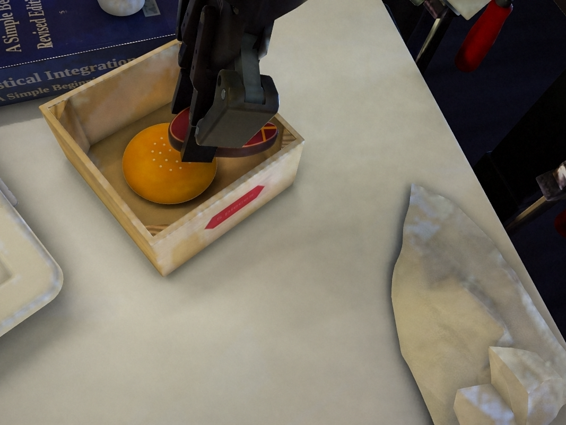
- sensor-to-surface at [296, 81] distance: 0.445 m
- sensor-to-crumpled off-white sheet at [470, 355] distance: 0.306 m
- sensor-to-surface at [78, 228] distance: 0.356 m
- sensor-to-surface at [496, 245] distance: 0.390 m
